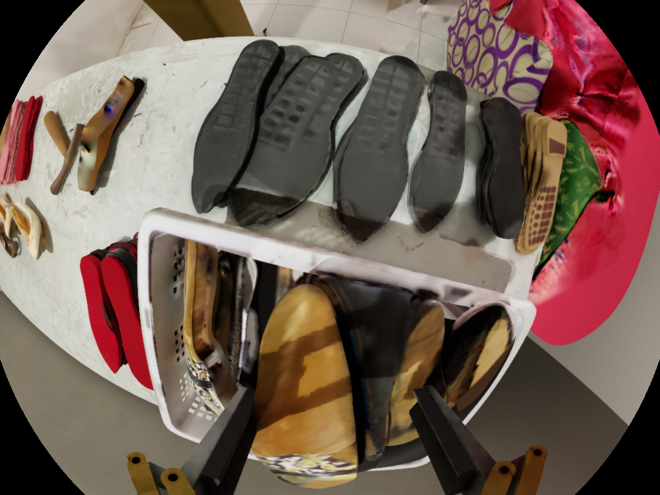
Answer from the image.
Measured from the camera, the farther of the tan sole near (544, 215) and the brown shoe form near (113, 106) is the tan sole.
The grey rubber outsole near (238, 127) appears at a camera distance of 25.2 cm.
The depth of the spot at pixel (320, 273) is 18.3 cm.
